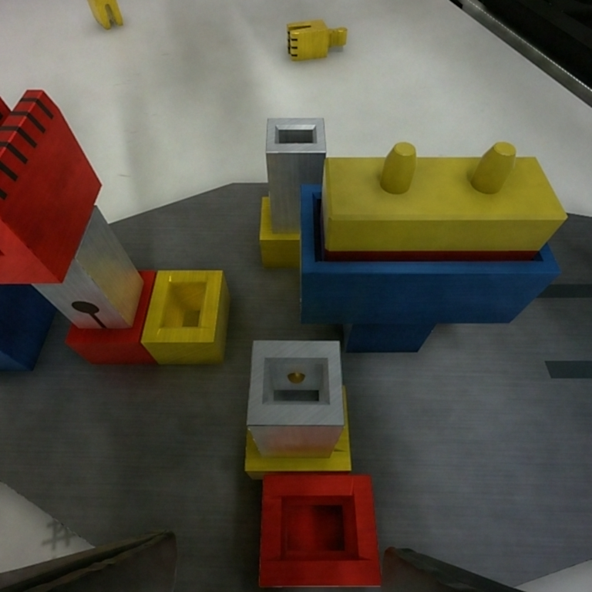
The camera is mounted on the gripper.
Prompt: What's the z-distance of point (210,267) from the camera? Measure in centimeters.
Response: 18.8 centimeters

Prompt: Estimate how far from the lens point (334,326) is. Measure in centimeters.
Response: 17.0 centimeters

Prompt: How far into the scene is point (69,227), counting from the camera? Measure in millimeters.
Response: 106 millimeters

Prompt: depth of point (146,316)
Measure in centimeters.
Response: 15.0 centimeters

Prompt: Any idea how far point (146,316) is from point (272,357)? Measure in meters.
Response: 0.081 meters

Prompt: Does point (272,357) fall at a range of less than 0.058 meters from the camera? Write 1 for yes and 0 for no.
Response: 0

